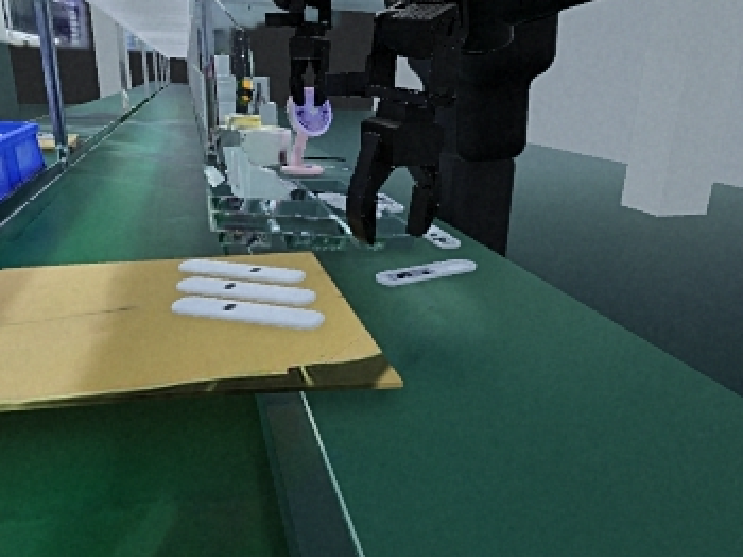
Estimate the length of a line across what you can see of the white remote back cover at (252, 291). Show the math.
Real size ≈ 15.4 cm
Edge pixels: (178, 283), (316, 298)
Apparent size = √((316 − 178)² + (298 − 283)²) = 139 px
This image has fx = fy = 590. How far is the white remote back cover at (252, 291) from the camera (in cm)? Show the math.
Distance from the camera = focal length × real size / apparent size = 590 × 15.4 / 139 = 65.4 cm
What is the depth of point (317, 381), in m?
0.452
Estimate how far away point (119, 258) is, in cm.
86.7
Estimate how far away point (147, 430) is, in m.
0.456
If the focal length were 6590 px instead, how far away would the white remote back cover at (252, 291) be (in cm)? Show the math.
Distance from the camera = focal length × real size / apparent size = 6590 × 15.4 / 139 = 730.1 cm
